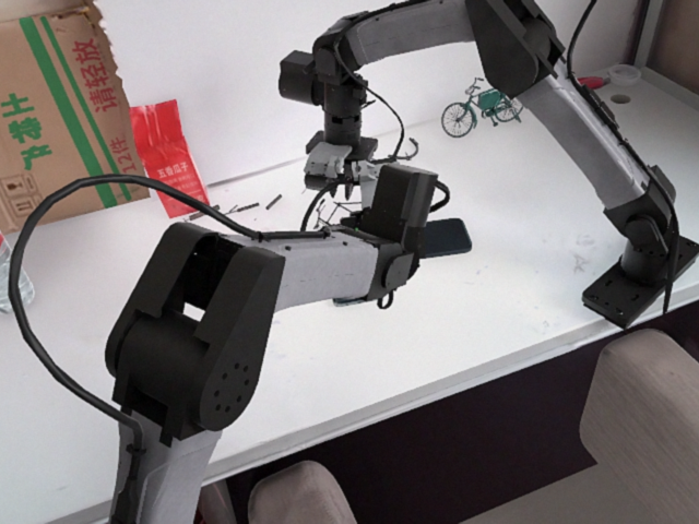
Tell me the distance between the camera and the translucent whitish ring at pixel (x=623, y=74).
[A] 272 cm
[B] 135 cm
[B]
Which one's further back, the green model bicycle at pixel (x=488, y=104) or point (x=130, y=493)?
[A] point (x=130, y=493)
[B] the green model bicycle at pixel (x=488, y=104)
[B]
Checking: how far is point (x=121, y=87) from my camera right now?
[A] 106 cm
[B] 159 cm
[A]
